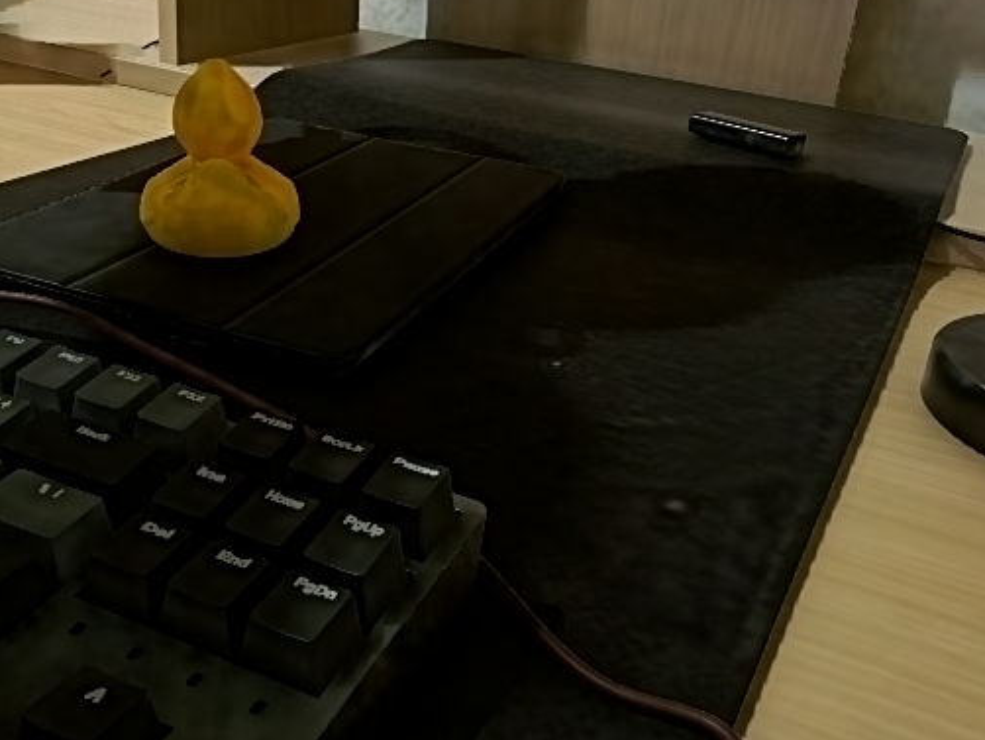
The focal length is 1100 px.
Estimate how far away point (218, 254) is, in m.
0.418
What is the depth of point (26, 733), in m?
0.184
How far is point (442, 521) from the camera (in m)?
0.246
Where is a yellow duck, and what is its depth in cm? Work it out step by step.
Position in the image: (220, 136)
Endpoints: (174, 101), (240, 256)
Span in pixels = √((240 - 174)² + (256 - 101)²) = 168 px
Physical span ≈ 6.5 cm
Distance from the camera = focal length · physical span / span in pixels = 1100 · 6.5 / 168 = 42.6 cm
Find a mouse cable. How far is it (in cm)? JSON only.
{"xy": [622, 695], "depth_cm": 23.8}
